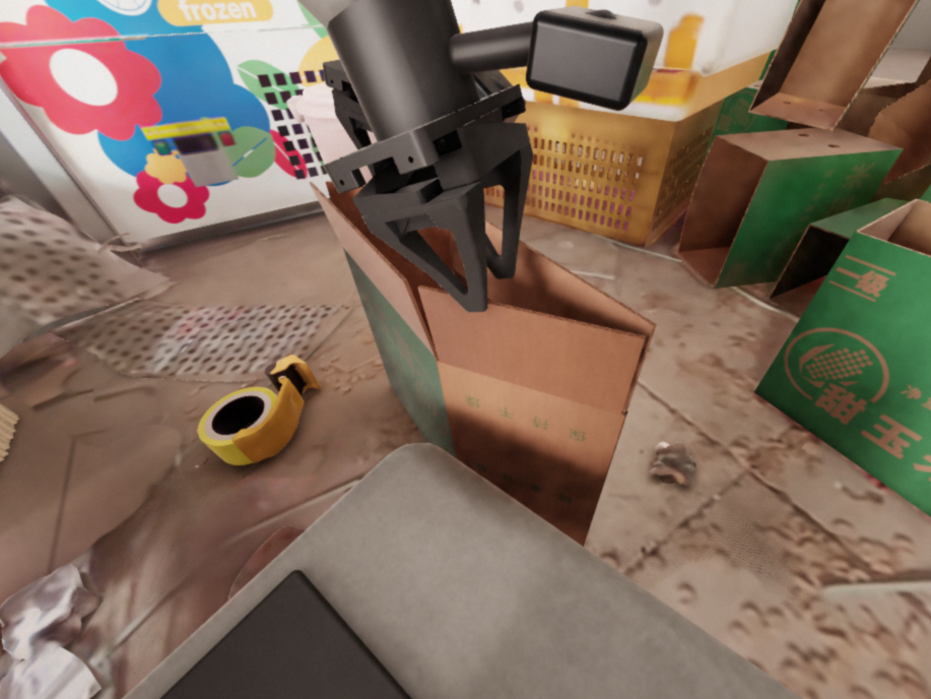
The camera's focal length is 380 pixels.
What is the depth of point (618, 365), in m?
0.240
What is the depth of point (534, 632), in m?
0.223
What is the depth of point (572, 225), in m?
1.059
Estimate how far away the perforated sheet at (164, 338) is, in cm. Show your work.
Actual size ≈ 50.0 cm
Opposite edges: (54, 334), (317, 345)
Apparent size = √((317 − 54)² + (345 − 334)²) = 263 px
Distance = focal length × actual size ÷ apparent size = 380 × 50.0 ÷ 263 = 72.2 cm
